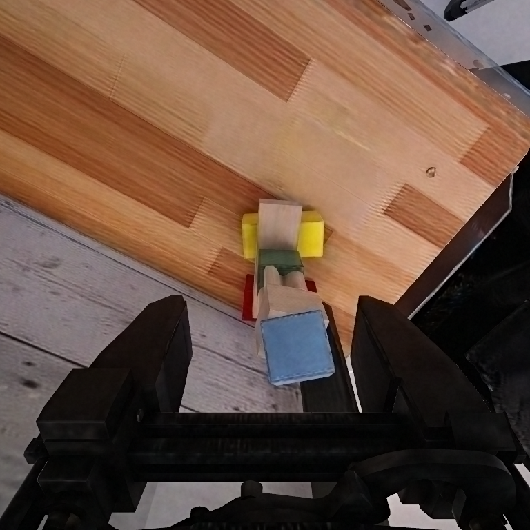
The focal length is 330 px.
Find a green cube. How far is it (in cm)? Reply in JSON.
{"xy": [281, 262], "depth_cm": 20.7}
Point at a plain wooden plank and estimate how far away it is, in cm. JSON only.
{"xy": [271, 218], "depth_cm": 22.0}
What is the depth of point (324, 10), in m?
0.21
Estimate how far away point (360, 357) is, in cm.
9.5
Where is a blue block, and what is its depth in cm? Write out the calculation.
Pixel: (303, 349)
Endpoints: (291, 314), (303, 380)
Size in pixels = √((303 − 291)² + (380 − 314)²) = 67 px
Actual size ≈ 3.1 cm
Distance from the camera = focal length × actual size ÷ size in pixels = 330 × 3.1 ÷ 67 = 15.3 cm
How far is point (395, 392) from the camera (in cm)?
7.4
